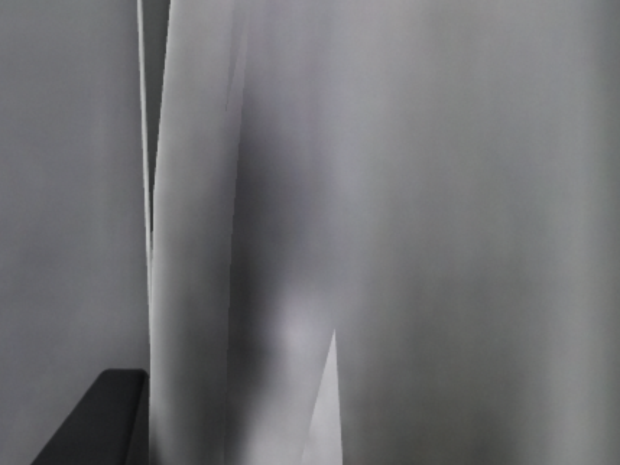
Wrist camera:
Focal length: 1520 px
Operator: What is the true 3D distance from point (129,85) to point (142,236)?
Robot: 0.017 metres
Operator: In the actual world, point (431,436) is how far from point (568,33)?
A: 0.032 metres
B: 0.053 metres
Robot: A
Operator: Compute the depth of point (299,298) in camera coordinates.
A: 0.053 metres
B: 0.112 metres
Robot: B
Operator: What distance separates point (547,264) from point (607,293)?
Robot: 0.007 metres
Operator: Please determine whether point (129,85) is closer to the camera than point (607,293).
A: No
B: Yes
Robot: A
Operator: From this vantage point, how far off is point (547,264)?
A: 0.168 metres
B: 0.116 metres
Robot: B
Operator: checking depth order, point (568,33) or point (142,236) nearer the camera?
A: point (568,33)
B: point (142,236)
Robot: A
